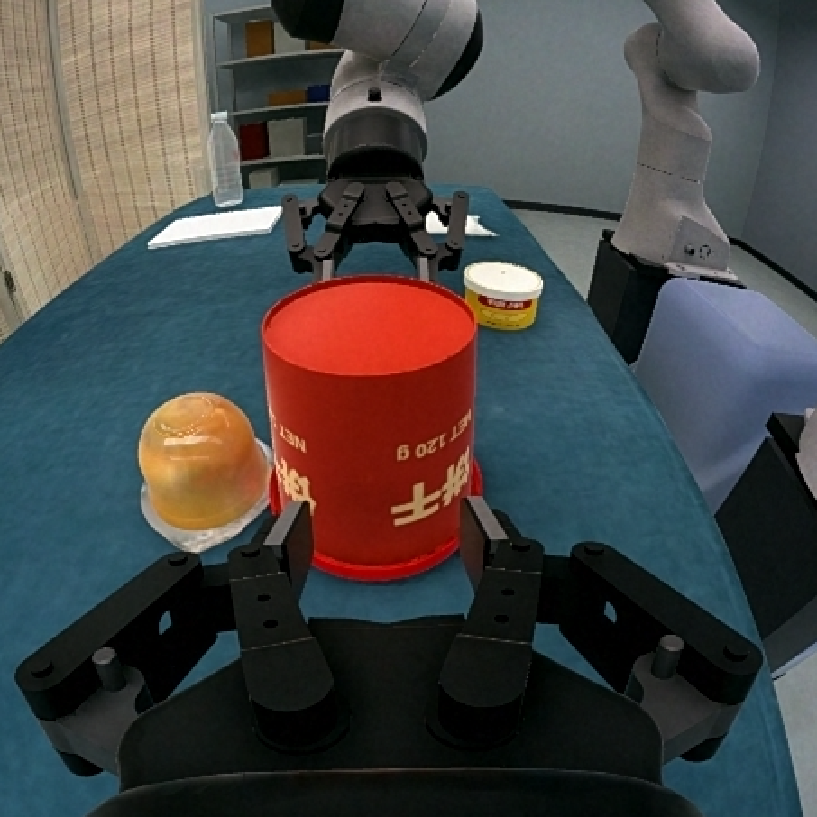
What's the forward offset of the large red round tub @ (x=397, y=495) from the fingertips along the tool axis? Around 3.7 centimeters forward.
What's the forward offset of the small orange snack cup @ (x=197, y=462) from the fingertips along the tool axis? Around 6.8 centimeters forward.
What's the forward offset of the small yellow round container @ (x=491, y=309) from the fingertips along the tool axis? Around 26.4 centimeters forward.
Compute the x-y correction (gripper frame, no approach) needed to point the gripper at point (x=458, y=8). Shift 5.9 centimeters right and 34.2 centimeters up.
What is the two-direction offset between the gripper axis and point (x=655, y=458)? Shift 18.7 centimeters right and 1.2 centimeters down.
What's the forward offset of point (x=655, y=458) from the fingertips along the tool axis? Around 12.3 centimeters forward.
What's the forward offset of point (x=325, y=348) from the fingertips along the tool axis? Around 3.5 centimeters forward.
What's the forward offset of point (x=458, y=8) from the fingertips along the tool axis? Around 16.9 centimeters forward.
